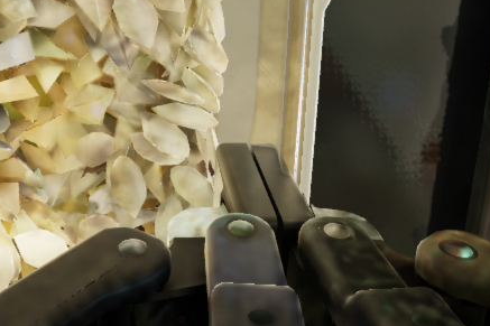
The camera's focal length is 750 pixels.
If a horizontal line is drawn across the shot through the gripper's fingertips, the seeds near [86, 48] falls above it.
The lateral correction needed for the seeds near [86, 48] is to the left.
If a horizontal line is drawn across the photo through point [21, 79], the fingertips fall below it.
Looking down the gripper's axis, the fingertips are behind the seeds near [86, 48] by 38 mm.
